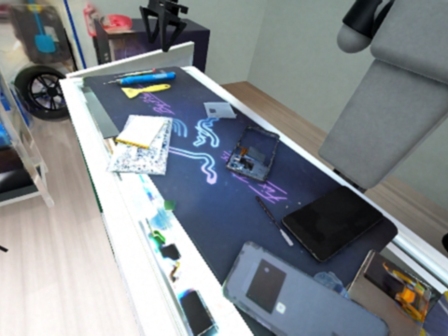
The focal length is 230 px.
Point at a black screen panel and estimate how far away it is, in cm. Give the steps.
Location: (325, 226)
Opposite edges: (318, 198), (350, 241)
Size in pixels = √((350 − 318)² + (241 − 198)²) = 54 px
Physical size ≈ 7.6 cm
Depth = focal length × physical size / size in pixels = 230 × 7.6 / 54 = 32.4 cm
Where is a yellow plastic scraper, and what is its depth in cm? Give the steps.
Location: (130, 91)
Opposite edges: (125, 93), (167, 89)
Size in pixels = √((167 − 125)² + (93 − 89)²) = 42 px
Physical size ≈ 11.2 cm
Depth = focal length × physical size / size in pixels = 230 × 11.2 / 42 = 61.3 cm
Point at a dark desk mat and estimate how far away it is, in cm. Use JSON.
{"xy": [203, 216], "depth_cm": 33.0}
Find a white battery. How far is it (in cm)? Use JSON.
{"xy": [138, 137], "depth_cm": 42.5}
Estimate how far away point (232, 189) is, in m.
0.375
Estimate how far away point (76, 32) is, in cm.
194.5
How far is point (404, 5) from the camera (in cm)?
40.3
